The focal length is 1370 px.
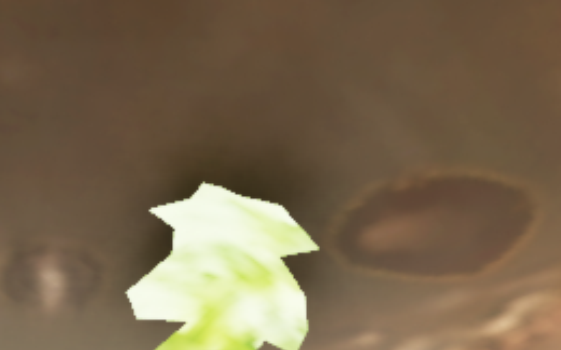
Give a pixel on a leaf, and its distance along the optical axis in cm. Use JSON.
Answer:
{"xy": [260, 292], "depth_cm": 12.1}

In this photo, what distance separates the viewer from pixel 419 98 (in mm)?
107

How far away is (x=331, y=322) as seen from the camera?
0.129 meters

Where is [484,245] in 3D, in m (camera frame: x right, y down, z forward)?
(0.018, 0.006, 0.121)

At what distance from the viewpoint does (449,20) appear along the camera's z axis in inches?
4.00

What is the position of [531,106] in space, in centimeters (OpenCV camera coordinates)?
(1.9, -0.5, 10.9)

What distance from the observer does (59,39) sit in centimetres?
10.0

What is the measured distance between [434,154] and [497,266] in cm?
1.7

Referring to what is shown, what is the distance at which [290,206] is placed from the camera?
116 mm

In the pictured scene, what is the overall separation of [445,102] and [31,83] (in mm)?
32

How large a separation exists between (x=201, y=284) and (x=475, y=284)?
2.5 cm

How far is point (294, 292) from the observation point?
119 millimetres

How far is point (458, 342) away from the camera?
13.2 cm

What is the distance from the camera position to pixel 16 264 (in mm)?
119
